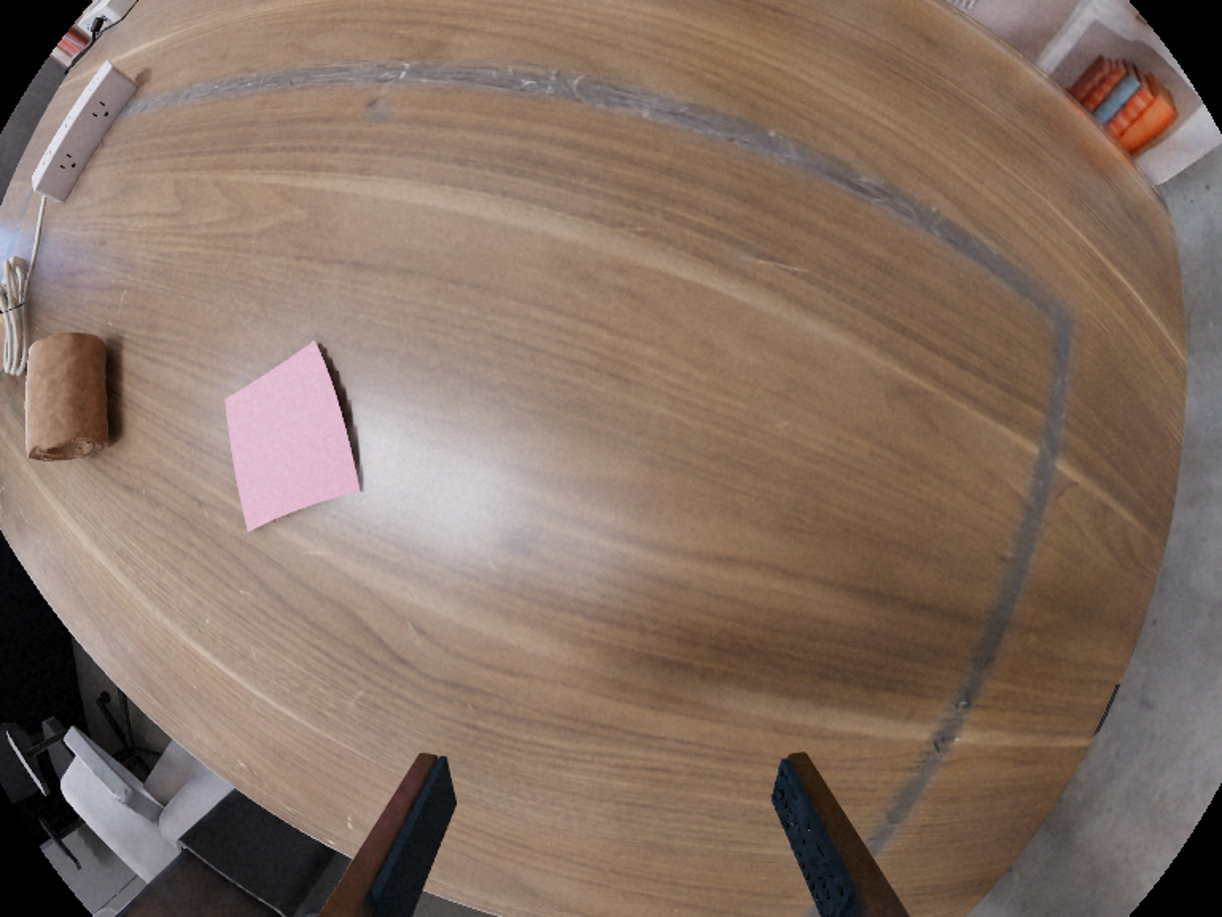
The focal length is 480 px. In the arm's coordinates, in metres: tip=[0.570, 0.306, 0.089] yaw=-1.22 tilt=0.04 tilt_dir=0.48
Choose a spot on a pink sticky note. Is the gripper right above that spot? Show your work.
Pink sticky note: pixel (279, 409)
Spot straight below the gripper: (613, 668)
Offset right in the picture ≈ -0.160 m
Offset up in the picture ≈ 0.116 m
Picture right, in the arm's axes = (cos(yaw), sin(yaw)) = (cos(-1.22), sin(-1.22)) = (0.344, -0.939)
Picture up, in the arm's axes = (-sin(yaw), cos(yaw)) = (0.939, 0.344)
Move = offset right × picture right + offset up × picture up = -0.160 × (0.344, -0.939) + 0.116 × (0.939, 0.344) = (0.054, 0.190) m
New position = tip + move = (0.570, 0.306) + (0.054, 0.190) = (0.624, 0.496) m
Length of the move = √(0.054² + 0.190²) = 0.198 m
Lined up (within 0.02 m)? 0.198 ≥ 0.02, so no
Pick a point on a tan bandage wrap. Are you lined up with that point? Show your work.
Tan bandage wrap: pixel (77, 430)
Spot straight below the gripper: (613, 668)
Offset right in the picture ≈ -0.330 m
Offset up in the picture ≈ 0.110 m
Picture right, in the arm's axes = (cos(yaw), sin(yaw)) = (cos(-1.22), sin(-1.22)) = (0.344, -0.939)
Picture up, in the arm's axes = (-sin(yaw), cos(yaw)) = (0.939, 0.344)
Move = offset right × picture right + offset up × picture up = -0.330 × (0.344, -0.939) + 0.110 × (0.939, 0.344) = (-0.010, 0.348) m
New position = tip + move = (0.570, 0.306) + (-0.010, 0.348) = (0.560, 0.654) m
Length of the move = √((-0.010)² + 0.348²) = 0.348 m
Lined up (within 0.02 m)? 0.348 ≥ 0.02, so no
